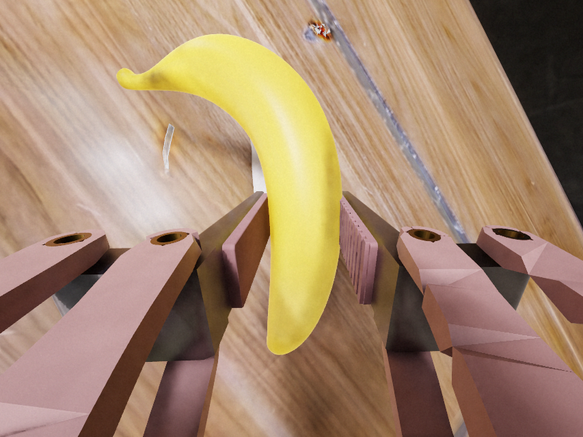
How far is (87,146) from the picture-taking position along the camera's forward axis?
15.3cm

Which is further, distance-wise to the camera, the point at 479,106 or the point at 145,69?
the point at 479,106

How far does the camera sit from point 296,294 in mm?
89

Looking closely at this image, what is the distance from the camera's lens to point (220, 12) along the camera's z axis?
0.185 meters

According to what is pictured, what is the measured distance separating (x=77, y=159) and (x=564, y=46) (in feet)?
1.915

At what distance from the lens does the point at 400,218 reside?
207mm

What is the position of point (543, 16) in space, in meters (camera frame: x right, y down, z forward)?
(0.368, -0.294, 0.260)

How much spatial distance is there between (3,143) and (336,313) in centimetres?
24.5

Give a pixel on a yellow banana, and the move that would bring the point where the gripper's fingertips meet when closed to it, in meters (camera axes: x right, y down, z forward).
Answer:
(243, 72), offset (-0.025, -0.054, -0.021)

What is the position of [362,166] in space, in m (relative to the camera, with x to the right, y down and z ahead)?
(0.075, -0.052, 0.202)

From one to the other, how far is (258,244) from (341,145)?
0.159 meters

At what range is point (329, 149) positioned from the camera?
8.5 cm

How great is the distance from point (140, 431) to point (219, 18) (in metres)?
0.304

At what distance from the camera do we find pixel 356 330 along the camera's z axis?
0.597ft

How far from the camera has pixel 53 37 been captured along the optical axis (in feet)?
0.512

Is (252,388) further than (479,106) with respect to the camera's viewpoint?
No

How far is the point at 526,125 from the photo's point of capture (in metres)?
0.284
